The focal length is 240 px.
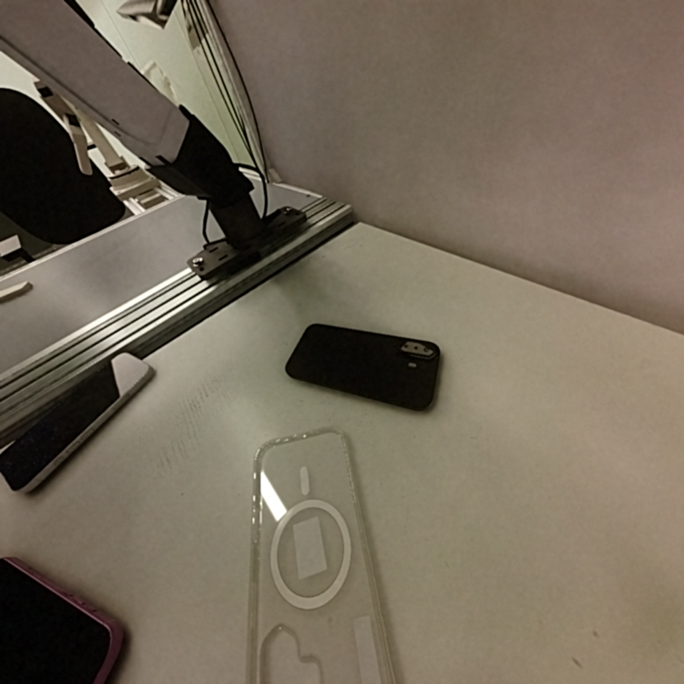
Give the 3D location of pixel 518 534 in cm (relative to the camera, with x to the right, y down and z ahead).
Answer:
(10.9, 11.8, 14.8)

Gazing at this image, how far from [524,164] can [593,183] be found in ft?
0.184

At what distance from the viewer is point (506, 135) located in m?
0.218

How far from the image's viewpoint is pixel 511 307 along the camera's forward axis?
25.2cm

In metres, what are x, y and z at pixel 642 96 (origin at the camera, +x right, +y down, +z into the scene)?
(0.196, -0.160, 0.157)

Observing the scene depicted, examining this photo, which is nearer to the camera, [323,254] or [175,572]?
[175,572]

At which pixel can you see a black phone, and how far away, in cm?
[408,387], 21.1 cm

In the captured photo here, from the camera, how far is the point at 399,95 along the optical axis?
266 mm

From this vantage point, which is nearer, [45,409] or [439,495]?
[439,495]

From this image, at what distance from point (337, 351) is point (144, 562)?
0.219 meters

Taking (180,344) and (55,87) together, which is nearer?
(55,87)

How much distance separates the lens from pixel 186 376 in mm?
280

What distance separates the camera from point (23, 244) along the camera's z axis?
1.038 m

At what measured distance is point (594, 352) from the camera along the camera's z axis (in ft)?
0.680

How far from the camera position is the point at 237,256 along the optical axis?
1.193 ft

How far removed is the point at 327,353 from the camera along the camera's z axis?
9.88 inches

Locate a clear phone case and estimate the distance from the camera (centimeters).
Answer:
(324, 557), 15.6 centimeters

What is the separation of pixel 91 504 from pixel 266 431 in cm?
16.2

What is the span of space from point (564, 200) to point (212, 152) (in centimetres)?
36.1
